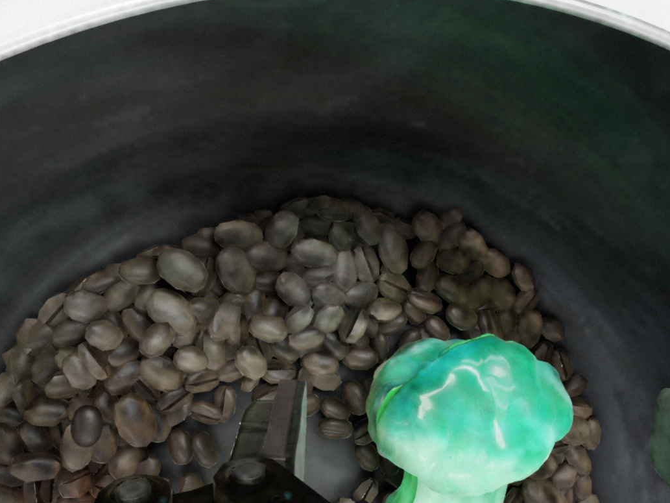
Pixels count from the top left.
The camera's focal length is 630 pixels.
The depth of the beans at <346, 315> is 18.0 cm.
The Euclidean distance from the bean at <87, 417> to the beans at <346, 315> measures 7.4 cm.
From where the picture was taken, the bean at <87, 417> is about 16.1 cm away.
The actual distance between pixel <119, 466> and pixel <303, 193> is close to 9.0 cm.
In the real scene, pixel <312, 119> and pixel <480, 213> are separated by 6.0 cm, point to point.
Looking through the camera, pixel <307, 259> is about 17.6 cm away.
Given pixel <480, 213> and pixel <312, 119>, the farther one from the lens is pixel <480, 213>.
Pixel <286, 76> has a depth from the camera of 12.0 cm.
